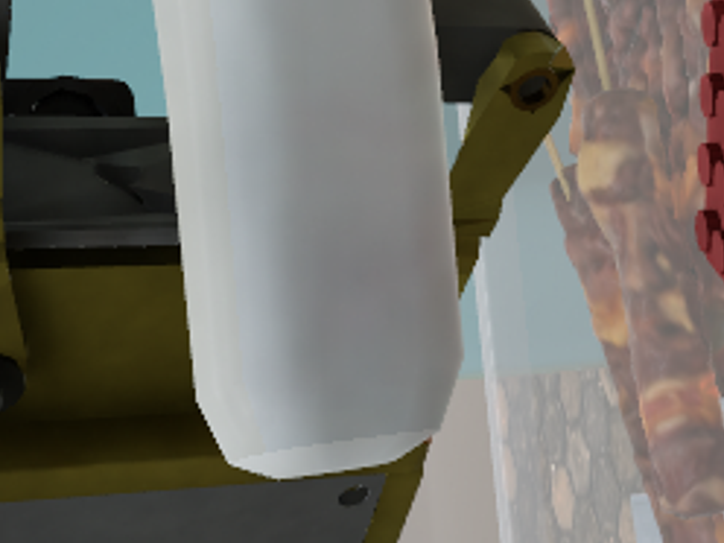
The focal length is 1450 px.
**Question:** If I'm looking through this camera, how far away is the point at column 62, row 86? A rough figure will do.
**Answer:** Approx. 8in.

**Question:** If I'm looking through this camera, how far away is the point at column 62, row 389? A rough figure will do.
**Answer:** Approx. 7in.

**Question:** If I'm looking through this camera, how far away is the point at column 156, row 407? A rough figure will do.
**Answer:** Approx. 8in.

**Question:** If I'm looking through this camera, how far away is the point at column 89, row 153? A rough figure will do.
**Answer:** Approx. 7in.

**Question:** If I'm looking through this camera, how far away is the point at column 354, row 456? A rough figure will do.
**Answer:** Approx. 4in.

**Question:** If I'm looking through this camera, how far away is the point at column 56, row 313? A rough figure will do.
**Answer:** Approx. 7in.

